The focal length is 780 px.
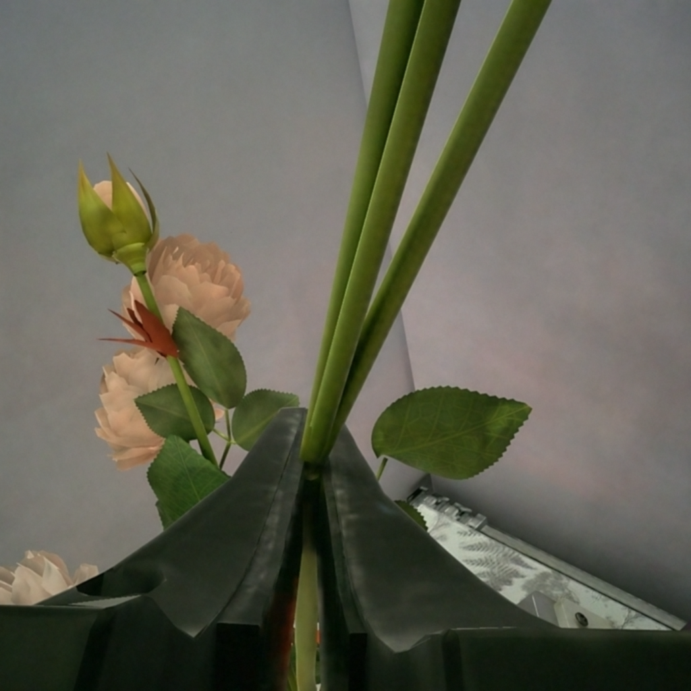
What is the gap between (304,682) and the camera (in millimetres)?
216

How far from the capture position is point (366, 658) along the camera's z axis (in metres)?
0.065

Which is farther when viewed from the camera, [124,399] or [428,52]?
[124,399]

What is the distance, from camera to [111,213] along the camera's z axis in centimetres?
23.7

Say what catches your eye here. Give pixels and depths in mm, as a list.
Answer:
- peach rose stem (142, 391): 282 mm

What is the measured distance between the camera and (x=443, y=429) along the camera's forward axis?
0.180 meters

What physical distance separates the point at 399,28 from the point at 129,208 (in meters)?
0.179

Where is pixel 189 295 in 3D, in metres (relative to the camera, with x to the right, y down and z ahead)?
(-0.052, -0.017, 0.259)

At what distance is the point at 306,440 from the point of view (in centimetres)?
11.3

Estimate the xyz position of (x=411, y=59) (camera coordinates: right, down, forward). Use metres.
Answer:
(0.006, -0.028, 0.075)

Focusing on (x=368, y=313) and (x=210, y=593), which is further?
(x=368, y=313)

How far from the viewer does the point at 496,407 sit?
174 millimetres

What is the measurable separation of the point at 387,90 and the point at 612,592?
70.3cm

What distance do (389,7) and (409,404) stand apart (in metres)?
0.111

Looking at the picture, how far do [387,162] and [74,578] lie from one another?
0.250m

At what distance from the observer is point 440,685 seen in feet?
0.112

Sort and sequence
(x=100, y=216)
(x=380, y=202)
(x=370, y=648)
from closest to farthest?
(x=370, y=648)
(x=380, y=202)
(x=100, y=216)

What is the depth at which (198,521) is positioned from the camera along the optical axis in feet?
0.296
